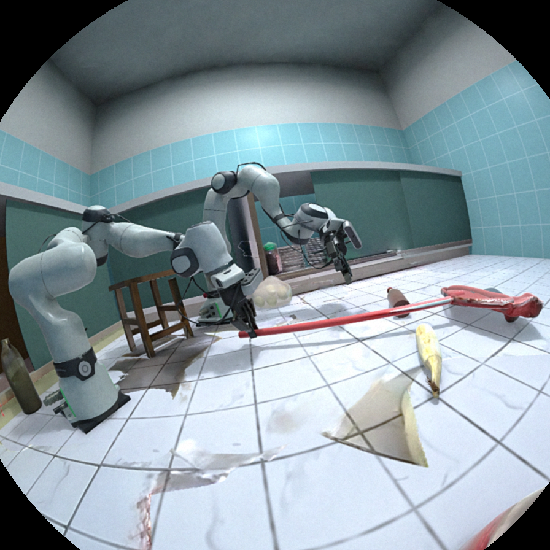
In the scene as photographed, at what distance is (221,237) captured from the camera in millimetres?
592

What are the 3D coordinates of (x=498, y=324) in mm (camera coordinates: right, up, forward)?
(609, -122, 393)

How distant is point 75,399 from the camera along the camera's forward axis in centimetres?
30.9

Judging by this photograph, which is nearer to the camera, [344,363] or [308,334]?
[344,363]

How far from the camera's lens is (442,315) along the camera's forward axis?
57.0 centimetres

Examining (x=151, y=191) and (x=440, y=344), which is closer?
(x=440, y=344)

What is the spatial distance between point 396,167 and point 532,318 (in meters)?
1.348

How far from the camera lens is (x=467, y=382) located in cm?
26.8

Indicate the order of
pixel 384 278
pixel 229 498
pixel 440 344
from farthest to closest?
pixel 384 278, pixel 440 344, pixel 229 498

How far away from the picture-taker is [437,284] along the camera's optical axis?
918 millimetres

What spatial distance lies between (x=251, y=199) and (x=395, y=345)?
1.068 meters

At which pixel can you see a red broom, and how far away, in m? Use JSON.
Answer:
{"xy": [530, 301], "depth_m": 0.274}

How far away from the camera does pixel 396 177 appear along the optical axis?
137.8 centimetres

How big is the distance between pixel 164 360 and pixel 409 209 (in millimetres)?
1709

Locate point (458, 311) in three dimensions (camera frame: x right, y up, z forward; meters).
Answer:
(0.597, -0.108, 0.560)

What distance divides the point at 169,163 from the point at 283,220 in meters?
1.495

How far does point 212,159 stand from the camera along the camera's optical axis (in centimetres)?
177.5

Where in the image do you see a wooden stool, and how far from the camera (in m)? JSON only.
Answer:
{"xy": [174, 328], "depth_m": 0.837}

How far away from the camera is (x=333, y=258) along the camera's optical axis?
2.238 ft
